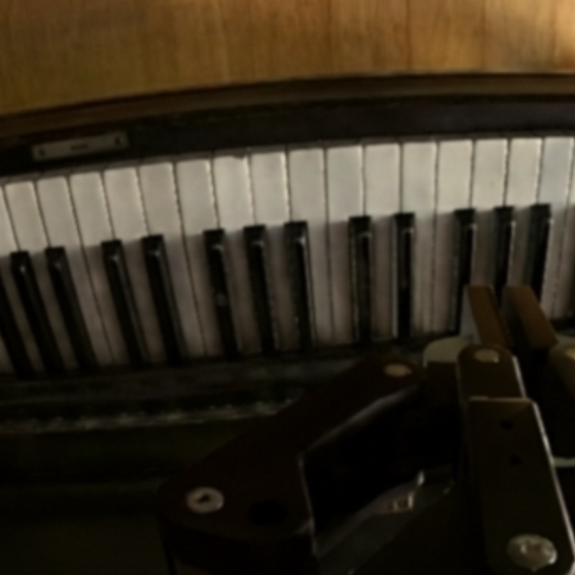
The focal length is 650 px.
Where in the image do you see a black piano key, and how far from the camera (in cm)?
[67, 313], 43.5 cm

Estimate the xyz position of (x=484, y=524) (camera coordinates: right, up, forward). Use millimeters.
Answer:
(24, -30, 74)

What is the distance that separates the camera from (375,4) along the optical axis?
1.035 metres

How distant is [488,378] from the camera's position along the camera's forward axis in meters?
0.113

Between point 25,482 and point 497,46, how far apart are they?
103.8 cm

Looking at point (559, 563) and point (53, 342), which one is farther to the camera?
point (53, 342)

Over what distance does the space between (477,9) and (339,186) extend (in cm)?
81.5

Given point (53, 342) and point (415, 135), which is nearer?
point (415, 135)

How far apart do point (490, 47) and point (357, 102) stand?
0.800m

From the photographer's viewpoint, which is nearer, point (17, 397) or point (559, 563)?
point (559, 563)

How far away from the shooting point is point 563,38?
1.051m

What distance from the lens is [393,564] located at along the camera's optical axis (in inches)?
3.08

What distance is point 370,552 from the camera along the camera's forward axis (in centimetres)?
37.8

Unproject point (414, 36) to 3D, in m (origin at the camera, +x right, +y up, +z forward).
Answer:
(0.211, 0.442, 1.060)

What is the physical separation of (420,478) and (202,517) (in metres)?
0.057

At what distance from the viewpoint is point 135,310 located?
448 millimetres

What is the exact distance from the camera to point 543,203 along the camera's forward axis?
0.414 meters

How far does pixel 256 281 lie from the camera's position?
1.394ft
